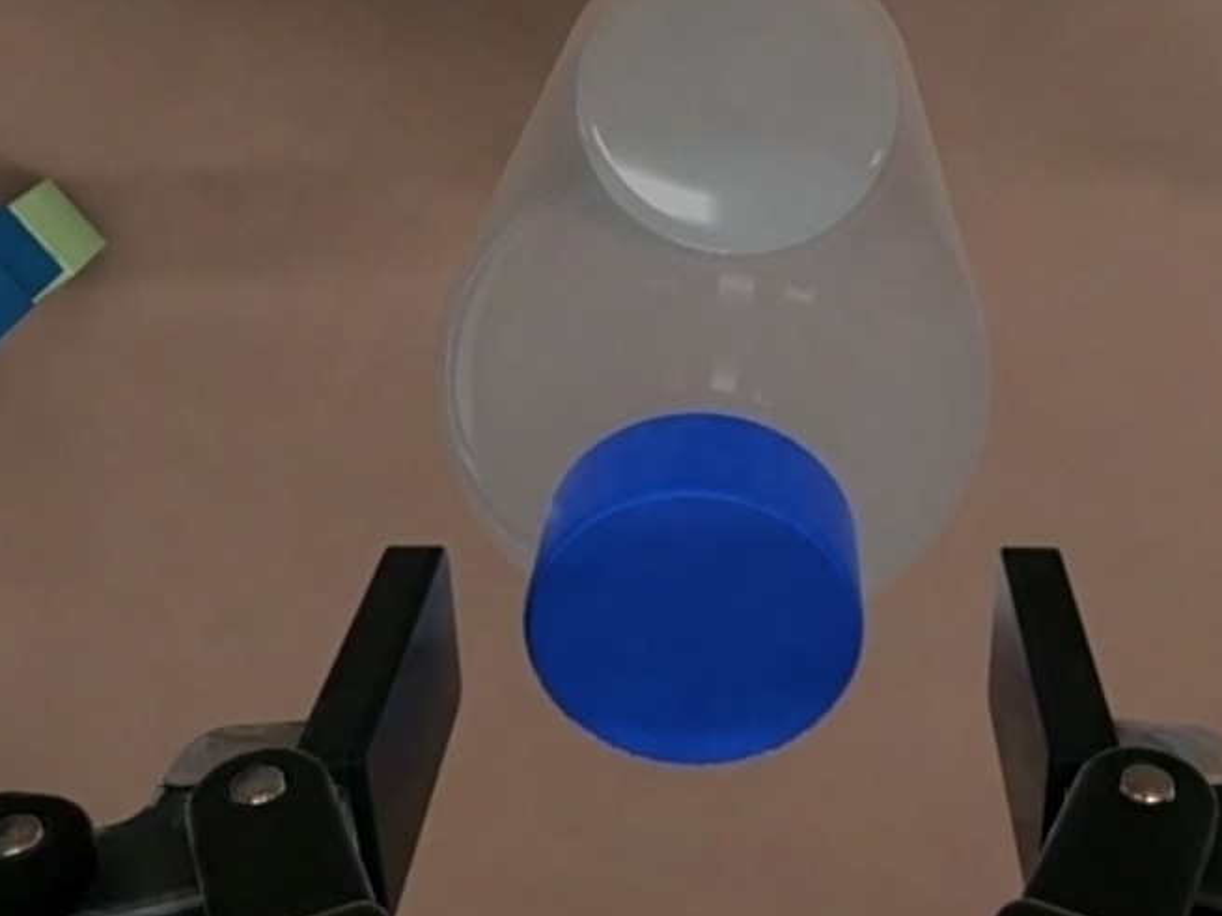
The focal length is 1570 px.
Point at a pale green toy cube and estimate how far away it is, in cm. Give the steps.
Pixel: (77, 235)
Opposite edges: (18, 199), (72, 274)
Size in pixels = sqrt((72 - 18)^2 + (274 - 199)^2) = 92 px
Actual size ≈ 2.0 cm
Depth = focal length * actual size / size in pixels = 1570 * 2.0 / 92 = 34.1 cm
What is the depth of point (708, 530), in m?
0.169
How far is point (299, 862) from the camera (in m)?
0.125
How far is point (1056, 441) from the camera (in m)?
0.398
